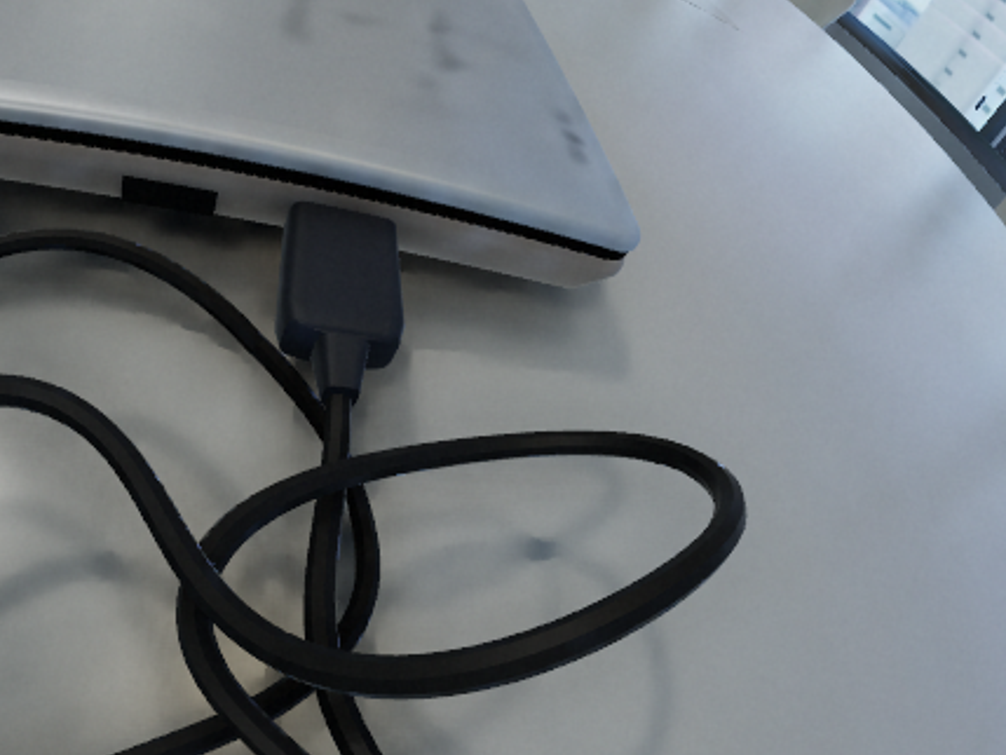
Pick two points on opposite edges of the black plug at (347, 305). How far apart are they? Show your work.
True size ≈ 1.5 cm
Edges: (277, 300), (403, 310)
Size in the image = √((403 − 277)² + (310 − 300)²) = 126 px
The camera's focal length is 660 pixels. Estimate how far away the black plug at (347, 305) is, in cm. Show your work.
Distance = focal length × true size ÷ size in the image = 660 × 1.5 ÷ 126 = 7.9 cm
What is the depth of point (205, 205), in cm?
8.3
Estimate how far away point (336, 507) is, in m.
0.06
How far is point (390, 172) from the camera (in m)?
0.08
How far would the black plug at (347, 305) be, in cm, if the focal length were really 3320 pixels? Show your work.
Distance = focal length × true size ÷ size in the image = 3320 × 1.5 ÷ 126 = 39.5 cm
